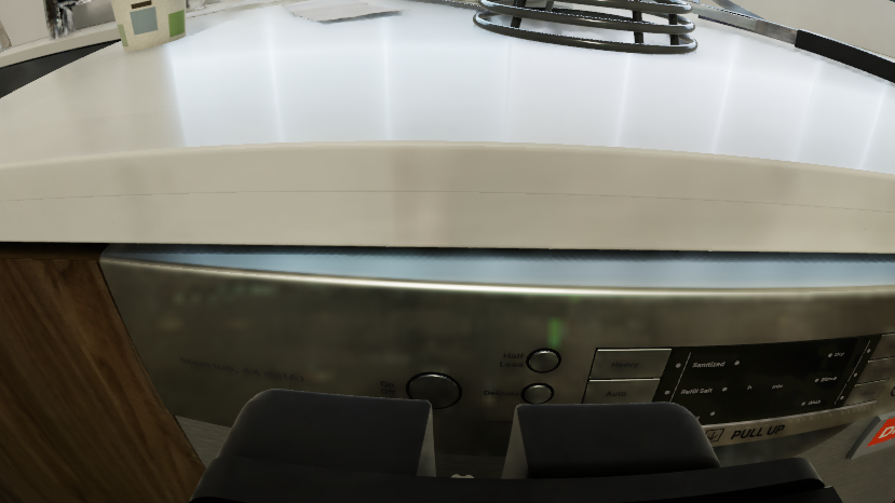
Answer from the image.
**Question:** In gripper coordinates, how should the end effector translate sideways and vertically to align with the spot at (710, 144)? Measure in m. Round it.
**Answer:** 0.09 m right; 0.10 m up

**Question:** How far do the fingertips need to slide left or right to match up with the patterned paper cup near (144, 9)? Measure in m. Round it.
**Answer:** 0.26 m left

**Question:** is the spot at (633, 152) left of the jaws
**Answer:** no

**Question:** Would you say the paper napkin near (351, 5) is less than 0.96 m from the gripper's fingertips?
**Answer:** yes

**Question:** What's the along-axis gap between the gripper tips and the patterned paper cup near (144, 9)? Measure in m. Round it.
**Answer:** ~0.25 m

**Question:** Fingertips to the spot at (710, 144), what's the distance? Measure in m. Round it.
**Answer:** ~0.14 m

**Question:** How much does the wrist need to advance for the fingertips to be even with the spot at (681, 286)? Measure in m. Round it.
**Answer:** ~0.04 m

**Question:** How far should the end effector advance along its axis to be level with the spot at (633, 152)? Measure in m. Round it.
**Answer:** ~0.04 m

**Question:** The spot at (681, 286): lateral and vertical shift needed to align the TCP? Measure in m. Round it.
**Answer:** 0.08 m right; 0.05 m up

